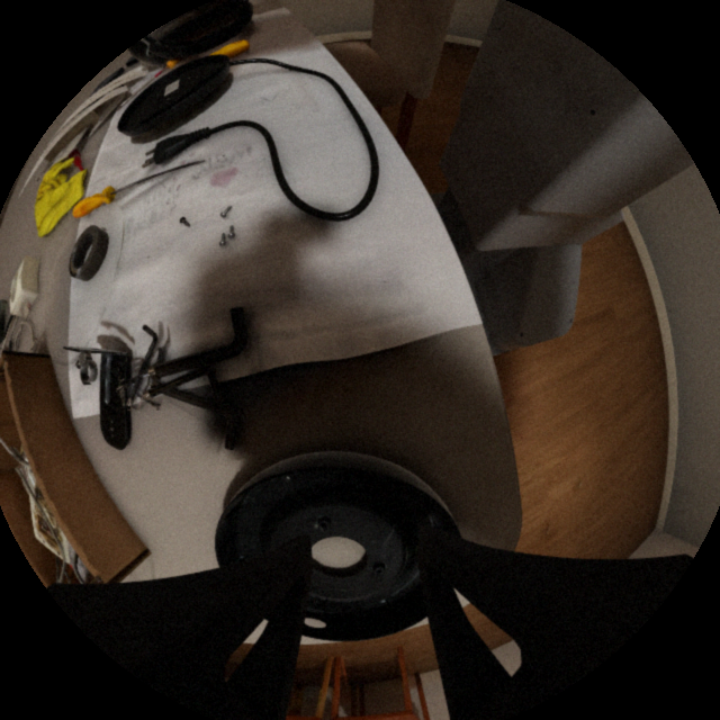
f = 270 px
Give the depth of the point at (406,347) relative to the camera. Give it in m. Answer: About 0.154 m
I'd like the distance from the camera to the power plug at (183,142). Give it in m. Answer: About 0.146 m
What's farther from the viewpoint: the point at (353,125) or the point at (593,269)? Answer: The point at (593,269)
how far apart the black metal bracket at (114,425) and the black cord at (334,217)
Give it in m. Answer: About 0.223 m
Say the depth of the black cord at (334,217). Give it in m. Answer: About 0.150 m
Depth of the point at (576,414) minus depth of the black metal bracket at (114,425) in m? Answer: About 0.753 m
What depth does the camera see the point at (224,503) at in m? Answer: About 0.148 m
